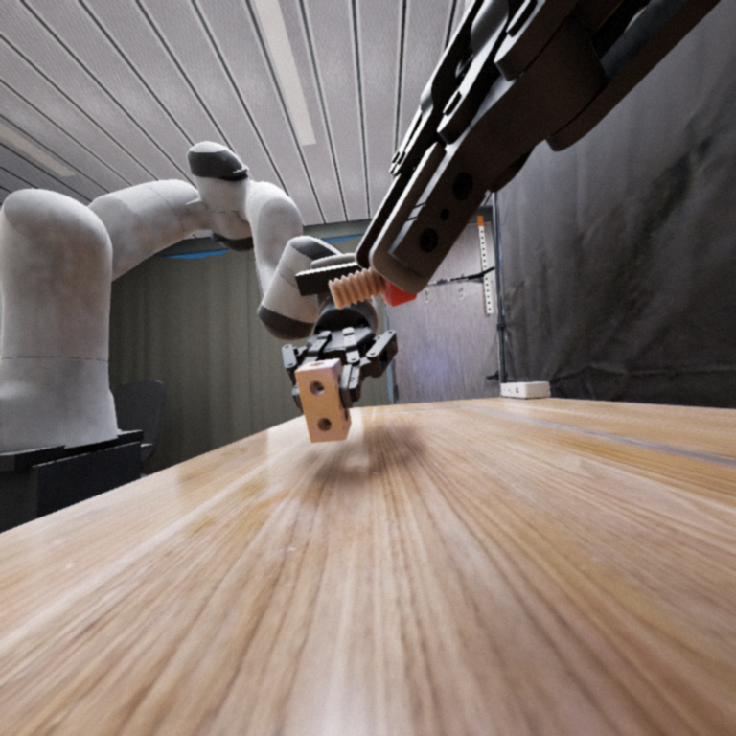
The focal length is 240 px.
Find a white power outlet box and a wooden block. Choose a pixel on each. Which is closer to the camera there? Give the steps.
White power outlet box: at (540, 390), depth ~ 68.1 cm
Wooden block: at (326, 392), depth ~ 18.1 cm
Compare the depths: 18.1 < 68.1
Closer: wooden block
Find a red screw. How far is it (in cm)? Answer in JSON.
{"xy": [368, 284], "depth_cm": 9.3}
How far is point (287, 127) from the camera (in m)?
1.349
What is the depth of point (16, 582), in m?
0.098
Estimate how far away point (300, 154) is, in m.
1.508
